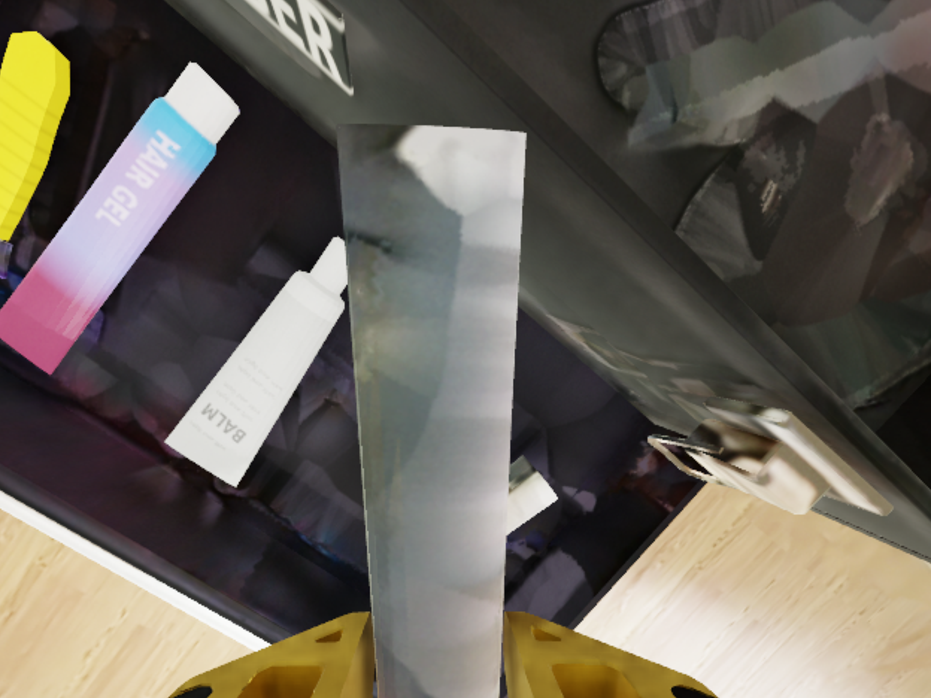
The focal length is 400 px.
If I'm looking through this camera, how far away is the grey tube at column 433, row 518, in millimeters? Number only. 73
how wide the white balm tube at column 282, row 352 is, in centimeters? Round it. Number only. 3
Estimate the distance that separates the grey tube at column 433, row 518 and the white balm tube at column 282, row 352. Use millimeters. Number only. 144
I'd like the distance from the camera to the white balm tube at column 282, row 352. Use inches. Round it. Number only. 8
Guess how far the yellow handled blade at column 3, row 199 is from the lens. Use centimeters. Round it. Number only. 18
